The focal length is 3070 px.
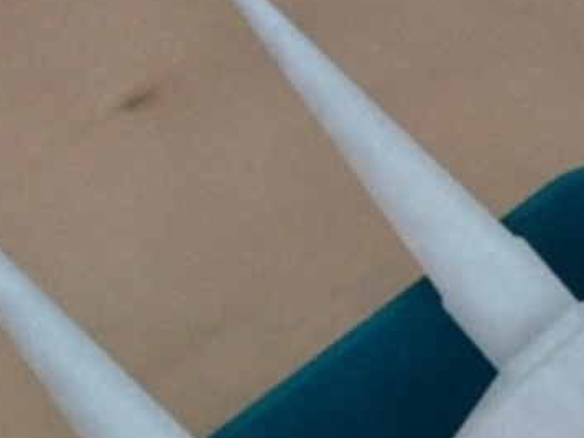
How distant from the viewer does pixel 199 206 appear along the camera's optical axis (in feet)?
1.770

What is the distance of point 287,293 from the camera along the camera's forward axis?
0.531 metres

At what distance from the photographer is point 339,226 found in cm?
53.9

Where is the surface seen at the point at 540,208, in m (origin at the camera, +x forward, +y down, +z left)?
(0.463, -0.002, -0.037)

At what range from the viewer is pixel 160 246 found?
0.535m

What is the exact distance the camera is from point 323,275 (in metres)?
0.534

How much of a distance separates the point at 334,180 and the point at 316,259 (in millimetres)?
17

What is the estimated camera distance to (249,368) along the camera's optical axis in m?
0.523

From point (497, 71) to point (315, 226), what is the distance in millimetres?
48

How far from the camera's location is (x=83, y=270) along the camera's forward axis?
532mm

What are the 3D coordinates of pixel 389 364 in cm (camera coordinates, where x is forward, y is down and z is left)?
(46.1, 2.2, -1.5)

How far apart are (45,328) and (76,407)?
1.2 cm

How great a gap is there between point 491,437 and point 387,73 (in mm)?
143

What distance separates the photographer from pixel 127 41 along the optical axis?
0.557 metres

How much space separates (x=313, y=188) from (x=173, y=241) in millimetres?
27

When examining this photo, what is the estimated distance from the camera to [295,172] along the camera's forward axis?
54.4cm

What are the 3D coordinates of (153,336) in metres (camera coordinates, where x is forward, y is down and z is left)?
(0.525, 0.020, 0.024)
